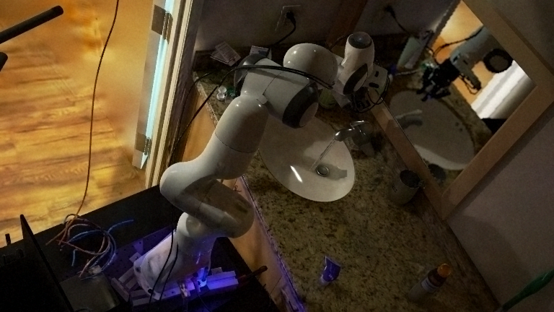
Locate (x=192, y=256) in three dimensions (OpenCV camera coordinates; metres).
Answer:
(-0.228, 0.272, 1.538)

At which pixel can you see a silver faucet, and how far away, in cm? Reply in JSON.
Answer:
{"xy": [366, 146], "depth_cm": 206.2}

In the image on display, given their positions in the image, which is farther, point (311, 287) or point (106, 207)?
point (106, 207)

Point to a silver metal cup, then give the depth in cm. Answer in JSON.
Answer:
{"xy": [402, 180], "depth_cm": 196.9}

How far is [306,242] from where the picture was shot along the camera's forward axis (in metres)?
1.760

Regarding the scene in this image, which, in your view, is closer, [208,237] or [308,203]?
[208,237]

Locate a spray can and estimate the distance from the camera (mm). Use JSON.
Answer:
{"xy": [429, 279], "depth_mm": 1637}

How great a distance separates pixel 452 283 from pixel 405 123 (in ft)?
1.807

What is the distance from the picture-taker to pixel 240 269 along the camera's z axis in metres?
1.769

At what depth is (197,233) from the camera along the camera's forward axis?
144.8 cm

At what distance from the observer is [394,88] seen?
198.0cm

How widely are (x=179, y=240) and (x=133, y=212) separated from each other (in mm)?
342

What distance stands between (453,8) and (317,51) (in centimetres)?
57.6

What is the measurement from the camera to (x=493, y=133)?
1633mm

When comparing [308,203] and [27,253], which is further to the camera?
[308,203]

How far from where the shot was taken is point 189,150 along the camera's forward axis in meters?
2.362

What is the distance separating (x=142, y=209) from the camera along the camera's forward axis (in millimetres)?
1809

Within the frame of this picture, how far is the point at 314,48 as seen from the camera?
1351 millimetres

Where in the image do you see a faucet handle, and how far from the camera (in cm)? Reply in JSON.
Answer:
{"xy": [366, 127], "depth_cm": 201.3}

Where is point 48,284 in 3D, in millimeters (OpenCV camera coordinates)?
(-526, 295, 1310)

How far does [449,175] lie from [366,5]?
2.229 feet
